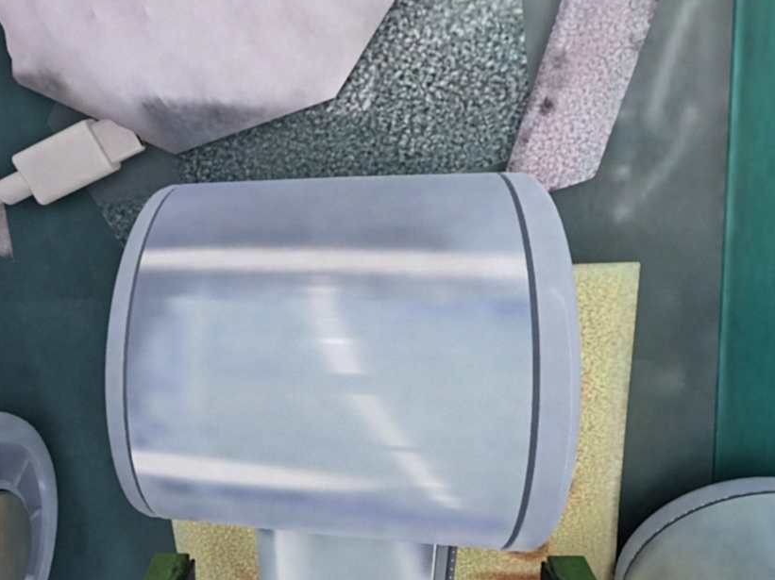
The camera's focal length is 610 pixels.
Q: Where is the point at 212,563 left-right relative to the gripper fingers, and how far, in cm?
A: 3.7 cm left
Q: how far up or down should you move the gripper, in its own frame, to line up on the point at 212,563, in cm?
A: 1.2 cm down
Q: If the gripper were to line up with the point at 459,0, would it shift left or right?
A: right
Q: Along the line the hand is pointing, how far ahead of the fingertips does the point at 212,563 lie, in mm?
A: 20 mm
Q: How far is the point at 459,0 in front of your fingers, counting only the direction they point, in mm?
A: 6 mm
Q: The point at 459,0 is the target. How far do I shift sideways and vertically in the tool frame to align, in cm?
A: 1.7 cm right, then 11.6 cm up
